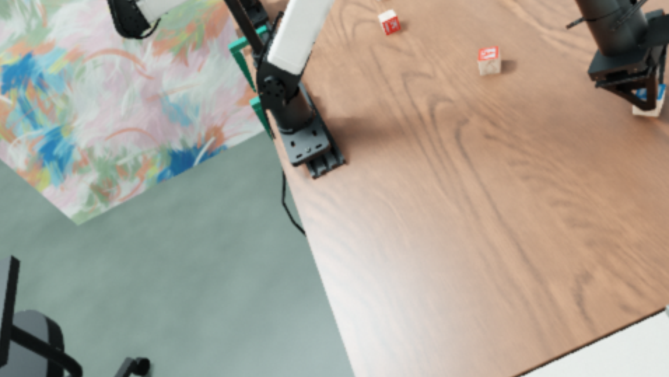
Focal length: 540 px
Query: Would you say pixel (45, 369) is behind pixel (112, 37), depth-wise, from the camera's view?
Result: no
Query: What's the depth of pixel (444, 213) in this frame, in metres?
Result: ~0.737 m
Query: Range to pixel (107, 49), in metres?
Result: ~1.889 m
Query: For pixel (6, 32) and pixel (403, 66), how much farther from the camera is the first, in metres?
Result: ~0.781 m
Query: depth from camera for pixel (612, 365)
(in metres)
Result: ~0.545 m
Query: Compute the norm of the vector from pixel (403, 66) to pixel (112, 37). (in metres)
Result: ~1.287 m
